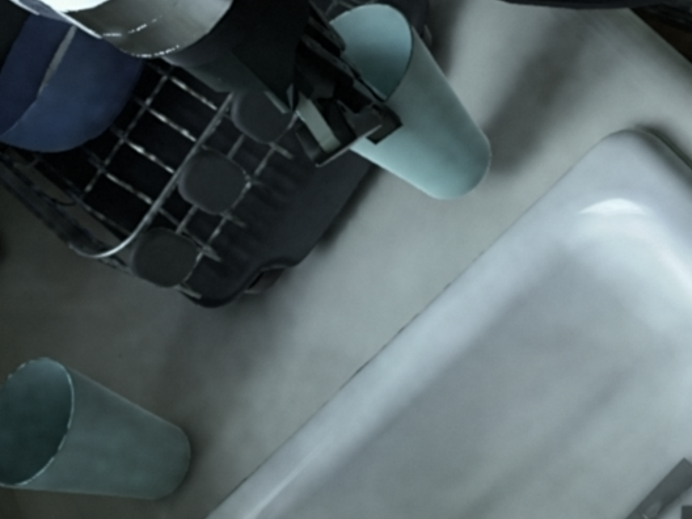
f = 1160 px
Measured in 3D, the distance from the teal cup at (x=104, y=452) to the spot at (x=76, y=211) is 33.3 centimetres.
The distance from the camera to the fork at (x=666, y=490) comes out to 83.8 centimetres.
The depth of the spot at (x=76, y=211) exceeds that of the teal cup at (x=104, y=452) by 27.4 centimetres.
Of the spot at (x=662, y=32) and the spot at (x=667, y=156), the one nearer the lens is the spot at (x=667, y=156).
The distance from the camera to the spot at (x=455, y=106) comes out to 73.7 centimetres.
The camera sees the spot at (x=19, y=400) at a depth of 85.1 centimetres.
